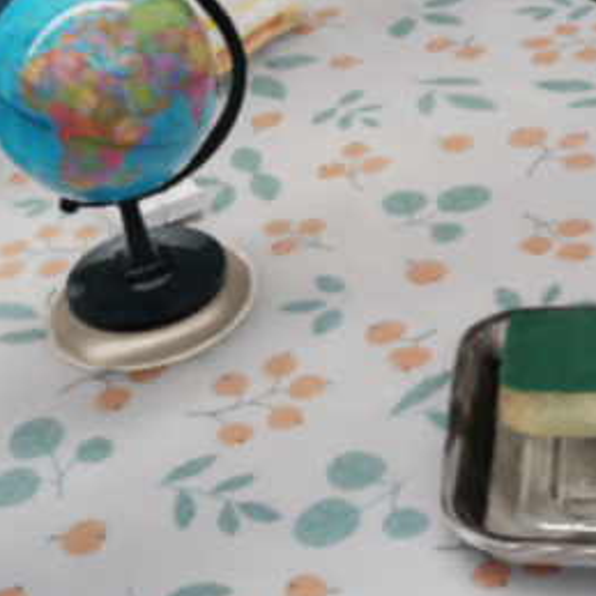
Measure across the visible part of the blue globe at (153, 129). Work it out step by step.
Actual span ≈ 14.0 cm
Opposite edges: (35, 183), (245, 88)
Span in pixels = √((245 - 35)² + (183 - 88)²) = 230 px
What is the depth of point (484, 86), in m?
1.095
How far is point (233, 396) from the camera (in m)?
0.835
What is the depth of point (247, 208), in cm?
100.8
